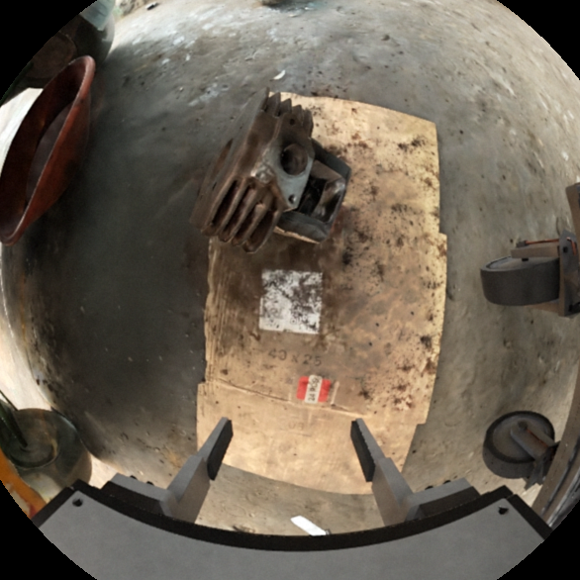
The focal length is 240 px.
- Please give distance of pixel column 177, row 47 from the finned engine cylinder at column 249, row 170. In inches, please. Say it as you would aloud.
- Twenty-four inches
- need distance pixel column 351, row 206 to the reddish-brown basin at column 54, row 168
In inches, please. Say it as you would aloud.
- Twenty-one inches
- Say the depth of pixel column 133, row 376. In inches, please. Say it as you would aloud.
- Sixteen inches
